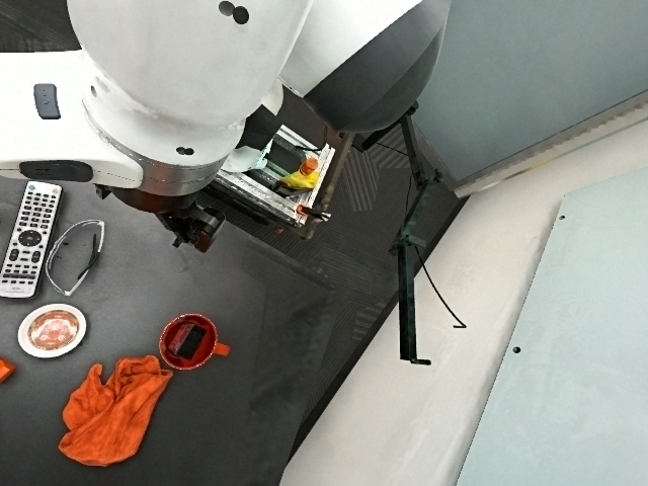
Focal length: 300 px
(1) how far away is the remote control seen at (46,206) from the camera in this shot
A. 20.9 in B. 32.9 in
Solution: A. 20.9 in
(2) how far away is the black eraser seen at (186,344) from the camera in this shot
A. 19.1 in B. 11.0 in C. 6.3 in
Solution: A. 19.1 in
(3) how far away is pixel (35,378) from the camera in this shot
A. 10.0 in B. 19.3 in
Solution: B. 19.3 in
